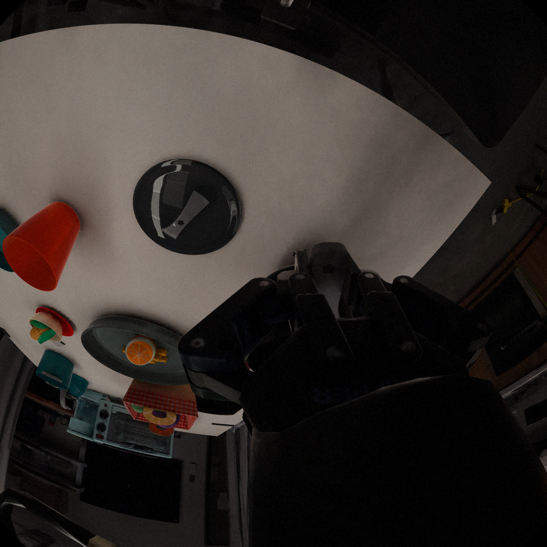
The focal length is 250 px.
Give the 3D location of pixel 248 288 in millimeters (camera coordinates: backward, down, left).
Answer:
(-117, 7, 12)

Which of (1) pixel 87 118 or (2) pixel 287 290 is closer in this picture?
(2) pixel 287 290

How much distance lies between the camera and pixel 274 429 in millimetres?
56

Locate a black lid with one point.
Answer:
[200, 194]

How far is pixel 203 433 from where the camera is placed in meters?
1.388

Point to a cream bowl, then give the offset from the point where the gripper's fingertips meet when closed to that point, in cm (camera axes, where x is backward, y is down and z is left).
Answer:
(43, 318), offset (-16.6, 9.3, 46.6)

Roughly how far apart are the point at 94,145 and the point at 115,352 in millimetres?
440

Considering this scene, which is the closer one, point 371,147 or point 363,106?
point 363,106

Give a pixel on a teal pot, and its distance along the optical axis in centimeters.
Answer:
(52, 365), 48.2 centimeters

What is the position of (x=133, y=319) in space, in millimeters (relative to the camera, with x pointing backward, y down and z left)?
(-354, 71, 219)

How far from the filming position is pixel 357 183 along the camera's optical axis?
0.717 ft

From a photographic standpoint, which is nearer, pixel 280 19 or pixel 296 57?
pixel 280 19

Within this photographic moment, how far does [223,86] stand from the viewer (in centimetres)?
15.4

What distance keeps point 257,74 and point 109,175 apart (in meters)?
0.164

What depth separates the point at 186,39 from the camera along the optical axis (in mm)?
122

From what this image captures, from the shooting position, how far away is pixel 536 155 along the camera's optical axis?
2.503 feet

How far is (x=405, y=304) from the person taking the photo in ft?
0.397

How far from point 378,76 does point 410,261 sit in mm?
822

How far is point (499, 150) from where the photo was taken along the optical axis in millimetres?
805

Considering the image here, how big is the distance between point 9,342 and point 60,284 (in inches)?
58.01
